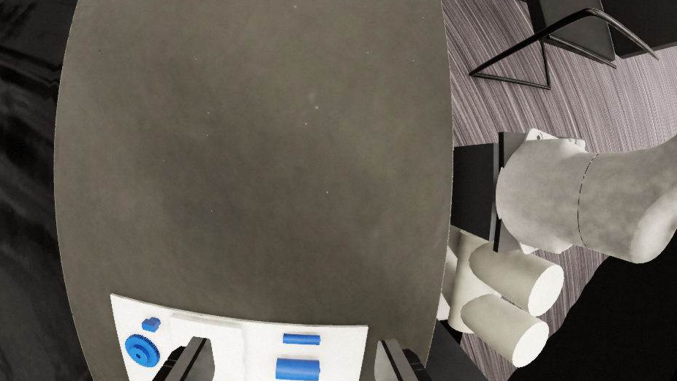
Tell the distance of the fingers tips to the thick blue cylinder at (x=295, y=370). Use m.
0.284
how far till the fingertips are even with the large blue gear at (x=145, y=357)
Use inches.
8.8
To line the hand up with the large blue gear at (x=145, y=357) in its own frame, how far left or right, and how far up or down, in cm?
23.5 left, 21.2 down
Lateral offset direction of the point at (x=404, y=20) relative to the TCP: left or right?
right
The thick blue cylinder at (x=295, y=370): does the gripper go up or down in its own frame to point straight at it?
down
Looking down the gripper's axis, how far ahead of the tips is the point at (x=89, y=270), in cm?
25.1
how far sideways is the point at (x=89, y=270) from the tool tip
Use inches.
13.1 left
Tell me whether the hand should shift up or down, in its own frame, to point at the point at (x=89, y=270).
down
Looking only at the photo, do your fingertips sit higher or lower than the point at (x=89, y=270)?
lower
